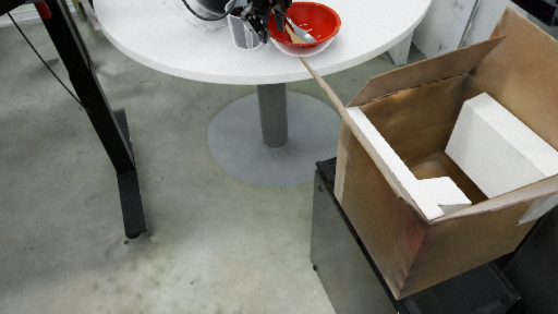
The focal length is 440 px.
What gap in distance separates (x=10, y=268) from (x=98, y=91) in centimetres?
66.2

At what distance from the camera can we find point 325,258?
119.0 cm

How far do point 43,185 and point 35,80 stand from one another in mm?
670

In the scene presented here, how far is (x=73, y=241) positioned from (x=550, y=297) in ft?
4.457

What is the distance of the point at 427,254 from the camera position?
0.684m

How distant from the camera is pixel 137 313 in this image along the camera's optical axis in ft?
4.250

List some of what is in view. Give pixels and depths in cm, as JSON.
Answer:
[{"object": "carton", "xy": [482, 181], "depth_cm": 78.5}, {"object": "utensil", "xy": [304, 38], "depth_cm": 94.2}]

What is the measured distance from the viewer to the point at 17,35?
2283 mm

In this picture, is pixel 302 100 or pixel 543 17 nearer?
pixel 543 17

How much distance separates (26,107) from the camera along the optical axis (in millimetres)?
1913

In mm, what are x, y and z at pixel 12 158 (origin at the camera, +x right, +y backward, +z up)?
(-1045, -1719, -6)

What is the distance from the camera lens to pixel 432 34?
193.8 cm

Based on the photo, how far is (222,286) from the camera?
1.340 metres

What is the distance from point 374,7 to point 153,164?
1.022m

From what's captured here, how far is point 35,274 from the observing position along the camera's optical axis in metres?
1.392

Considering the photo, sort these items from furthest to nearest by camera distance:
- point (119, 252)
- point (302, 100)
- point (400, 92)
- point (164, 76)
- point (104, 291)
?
point (164, 76)
point (302, 100)
point (119, 252)
point (104, 291)
point (400, 92)

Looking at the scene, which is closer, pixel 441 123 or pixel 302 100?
pixel 441 123

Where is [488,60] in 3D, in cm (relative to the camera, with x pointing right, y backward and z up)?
(36.9, -77.0, 16.9)
